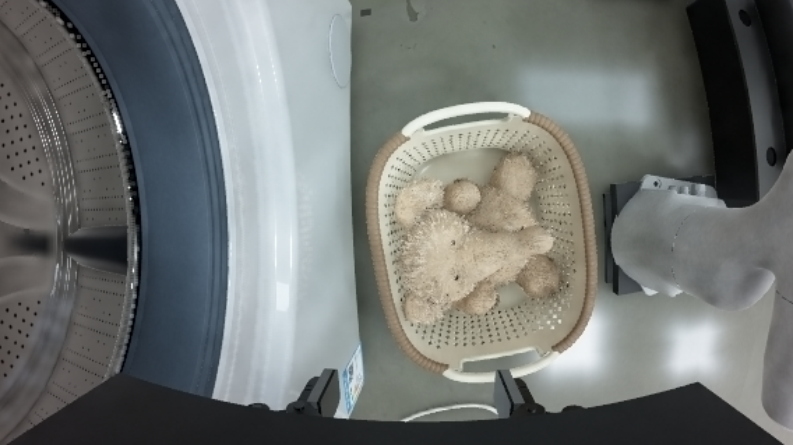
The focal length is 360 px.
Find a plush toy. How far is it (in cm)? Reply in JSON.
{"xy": [472, 246], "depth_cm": 37.9}
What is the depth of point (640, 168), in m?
0.503
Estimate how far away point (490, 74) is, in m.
0.510
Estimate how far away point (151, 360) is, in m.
0.188
